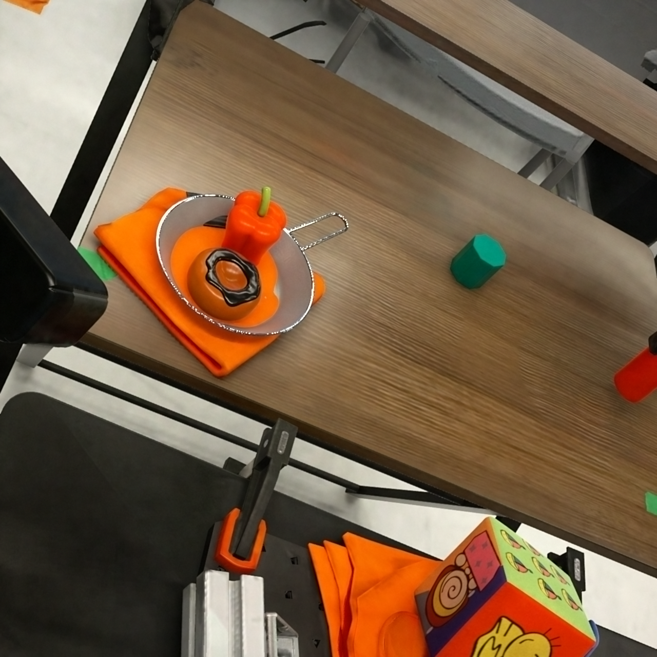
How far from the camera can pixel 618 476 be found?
882 millimetres

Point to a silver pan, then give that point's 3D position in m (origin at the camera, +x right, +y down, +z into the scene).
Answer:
(290, 287), at (-0.032, -0.034, 0.772)

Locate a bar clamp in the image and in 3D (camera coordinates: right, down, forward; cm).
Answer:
(240, 543), at (-5.8, 14.0, 60.7)

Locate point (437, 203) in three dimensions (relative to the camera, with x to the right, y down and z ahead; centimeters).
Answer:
(11.5, -13.1, 97.6)

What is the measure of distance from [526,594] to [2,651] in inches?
12.30

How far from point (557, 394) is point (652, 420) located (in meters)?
0.126

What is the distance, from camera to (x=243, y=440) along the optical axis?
149.6 centimetres

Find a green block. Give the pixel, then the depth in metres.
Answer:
(472,260), 0.900 metres

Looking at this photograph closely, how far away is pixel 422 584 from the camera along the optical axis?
2.155 feet

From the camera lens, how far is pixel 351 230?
2.902ft

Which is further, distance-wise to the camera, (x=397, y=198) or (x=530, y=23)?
(x=530, y=23)

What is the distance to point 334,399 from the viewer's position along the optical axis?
0.760 metres

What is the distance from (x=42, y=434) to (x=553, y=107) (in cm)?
61.3

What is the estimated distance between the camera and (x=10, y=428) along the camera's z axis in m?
0.603

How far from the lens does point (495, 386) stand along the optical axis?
34.04 inches

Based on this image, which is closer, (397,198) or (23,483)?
(23,483)

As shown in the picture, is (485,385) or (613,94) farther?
(613,94)

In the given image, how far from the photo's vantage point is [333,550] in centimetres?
65.4

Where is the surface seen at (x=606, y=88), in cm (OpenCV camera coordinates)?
(30.7, -26.5, 102.5)

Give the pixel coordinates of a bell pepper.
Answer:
(251, 223)

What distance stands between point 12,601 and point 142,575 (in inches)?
3.24
